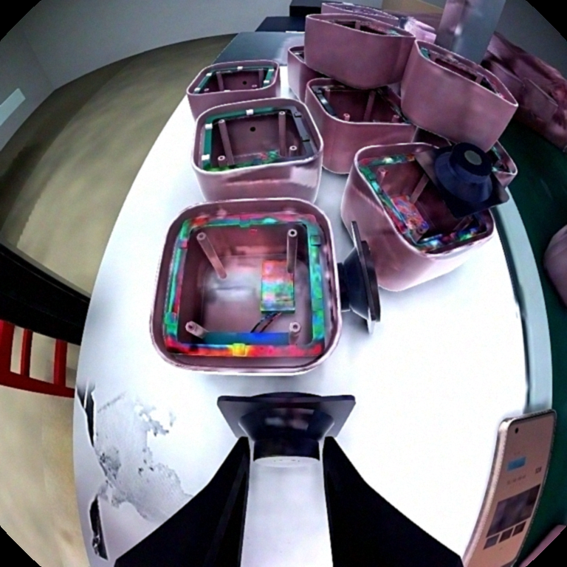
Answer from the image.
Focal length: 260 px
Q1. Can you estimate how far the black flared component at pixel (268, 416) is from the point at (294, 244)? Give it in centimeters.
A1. 8.1 centimetres

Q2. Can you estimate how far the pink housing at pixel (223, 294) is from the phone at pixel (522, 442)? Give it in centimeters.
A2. 25.8 centimetres

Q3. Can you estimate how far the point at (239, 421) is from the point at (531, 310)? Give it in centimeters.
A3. 25.8 centimetres

